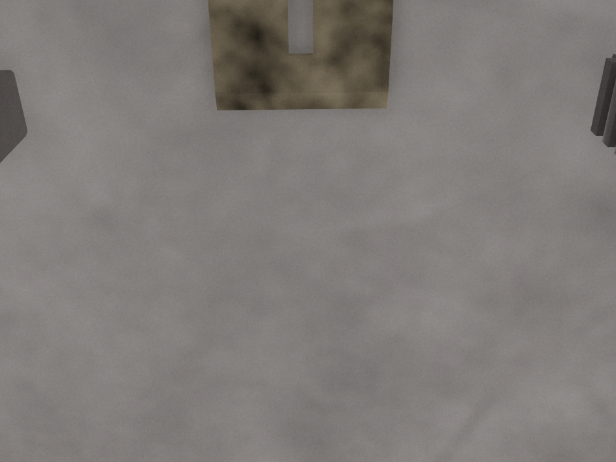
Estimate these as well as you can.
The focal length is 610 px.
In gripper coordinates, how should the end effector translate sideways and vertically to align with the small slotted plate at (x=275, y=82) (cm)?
Left: 0.6 cm; down: 1.7 cm.
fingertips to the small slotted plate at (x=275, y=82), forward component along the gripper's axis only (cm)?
5.3 cm.
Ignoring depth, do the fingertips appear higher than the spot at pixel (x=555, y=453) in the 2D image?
Yep.
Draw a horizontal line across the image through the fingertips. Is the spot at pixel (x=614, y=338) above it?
Nope.
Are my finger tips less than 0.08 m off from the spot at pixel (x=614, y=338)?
Nope.
